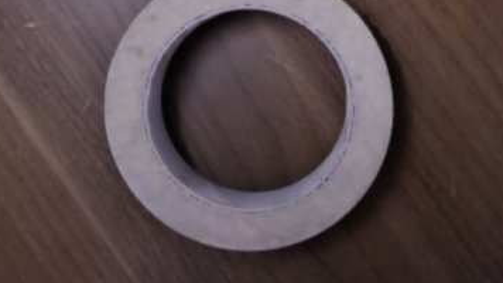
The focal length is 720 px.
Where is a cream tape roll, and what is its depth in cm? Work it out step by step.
Position in the image: (216, 208)
Endpoints: (104, 107), (392, 107)
Size in pixels = 392 - 104 = 288 px
True size ≈ 11.3 cm
Distance = focal length × true size / size in pixels = 720 × 11.3 / 288 = 28.3 cm
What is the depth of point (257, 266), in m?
0.314
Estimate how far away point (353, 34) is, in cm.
28.2
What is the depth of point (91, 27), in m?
0.305
